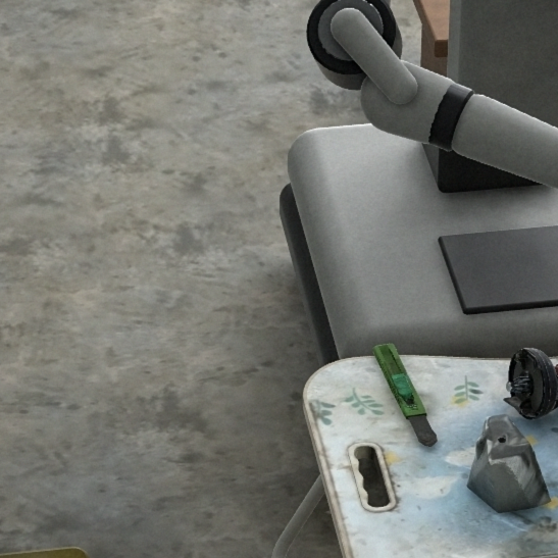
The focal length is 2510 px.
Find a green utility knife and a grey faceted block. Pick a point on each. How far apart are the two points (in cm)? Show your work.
Green utility knife: pixel (408, 391), depth: about 258.7 cm
Grey faceted block: pixel (494, 467), depth: about 242.5 cm
Difference in the image plane: about 10.5 cm
Depth difference = 258.7 - 242.5 = 16.2 cm
Straight-line distance = sqrt(difference in the image plane^2 + depth difference^2) = sqrt(10.5^2 + 16.2^2) = 19.3 cm
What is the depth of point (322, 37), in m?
2.435
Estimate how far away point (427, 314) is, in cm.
279.1
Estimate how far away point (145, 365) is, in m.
3.048
